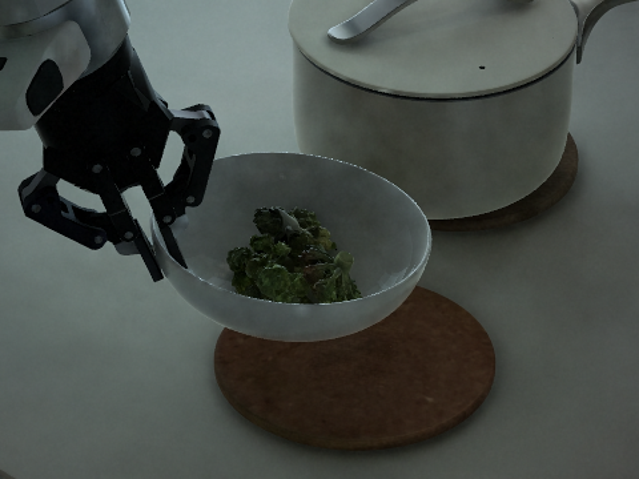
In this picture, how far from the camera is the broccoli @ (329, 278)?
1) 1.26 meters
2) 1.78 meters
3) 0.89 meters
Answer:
2
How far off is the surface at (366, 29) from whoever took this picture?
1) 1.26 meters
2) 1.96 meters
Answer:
2
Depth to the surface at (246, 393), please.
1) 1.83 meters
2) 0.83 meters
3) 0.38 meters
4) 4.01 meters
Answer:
1
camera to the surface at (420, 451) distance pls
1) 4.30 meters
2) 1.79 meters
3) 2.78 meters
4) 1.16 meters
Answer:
2
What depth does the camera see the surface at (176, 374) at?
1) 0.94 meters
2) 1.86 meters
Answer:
2
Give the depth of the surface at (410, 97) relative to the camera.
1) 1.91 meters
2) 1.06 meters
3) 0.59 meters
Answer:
1
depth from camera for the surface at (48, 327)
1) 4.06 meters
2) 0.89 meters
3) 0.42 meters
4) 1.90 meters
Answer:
4
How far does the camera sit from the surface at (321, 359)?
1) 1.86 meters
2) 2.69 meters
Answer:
1
